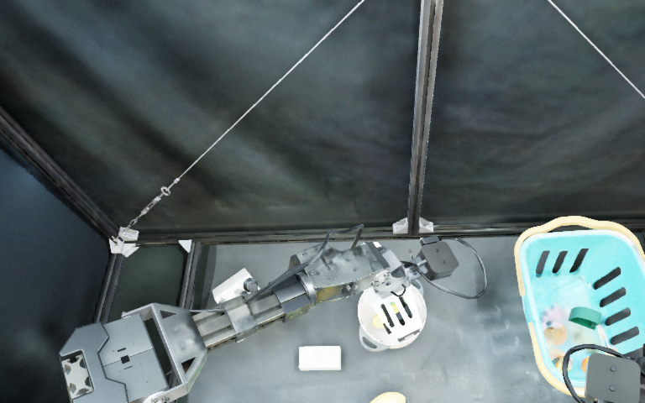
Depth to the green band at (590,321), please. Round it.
0.86 metres.
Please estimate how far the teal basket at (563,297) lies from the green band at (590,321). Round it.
0.06 metres.
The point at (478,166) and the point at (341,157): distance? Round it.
0.22 metres.
